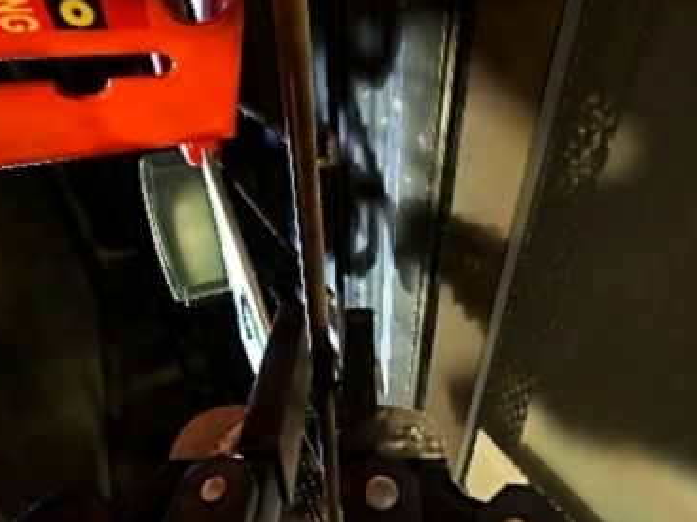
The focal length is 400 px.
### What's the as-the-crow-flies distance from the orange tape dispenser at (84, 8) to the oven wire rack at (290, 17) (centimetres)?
3.5 cm

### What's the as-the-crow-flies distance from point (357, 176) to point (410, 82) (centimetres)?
7.6 cm

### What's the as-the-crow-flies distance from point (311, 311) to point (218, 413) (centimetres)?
2.5 cm

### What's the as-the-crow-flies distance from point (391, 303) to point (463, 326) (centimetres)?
5.9 cm

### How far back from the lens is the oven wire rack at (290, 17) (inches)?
2.0 in

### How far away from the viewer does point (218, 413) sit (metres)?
0.076 m

